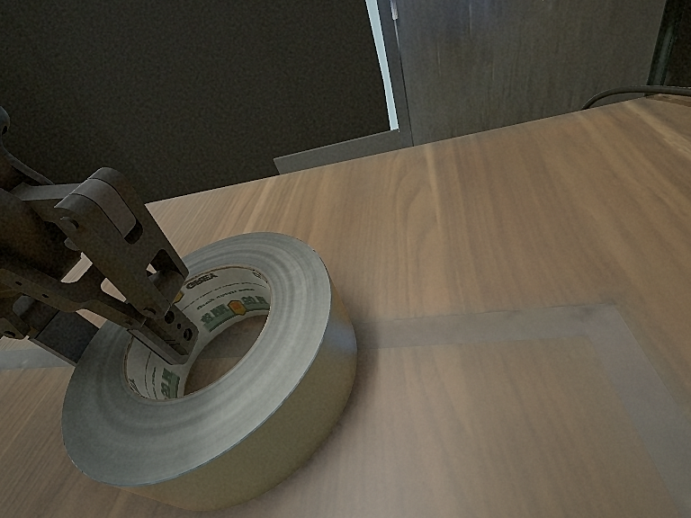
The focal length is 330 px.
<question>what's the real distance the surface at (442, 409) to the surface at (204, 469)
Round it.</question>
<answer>I get 4 inches.</answer>
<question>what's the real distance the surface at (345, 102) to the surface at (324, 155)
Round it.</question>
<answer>I get 9 inches.</answer>
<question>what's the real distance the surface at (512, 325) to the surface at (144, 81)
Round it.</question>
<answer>I get 70 inches.</answer>
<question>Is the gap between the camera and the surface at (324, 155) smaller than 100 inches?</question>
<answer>Yes</answer>
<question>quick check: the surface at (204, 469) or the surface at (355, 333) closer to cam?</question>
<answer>That would be the surface at (204, 469).</answer>
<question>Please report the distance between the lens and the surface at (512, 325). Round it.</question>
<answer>Roughly 7 inches.</answer>
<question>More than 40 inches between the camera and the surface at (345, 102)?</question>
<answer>Yes</answer>
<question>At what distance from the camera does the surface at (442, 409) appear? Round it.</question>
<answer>6 inches.</answer>
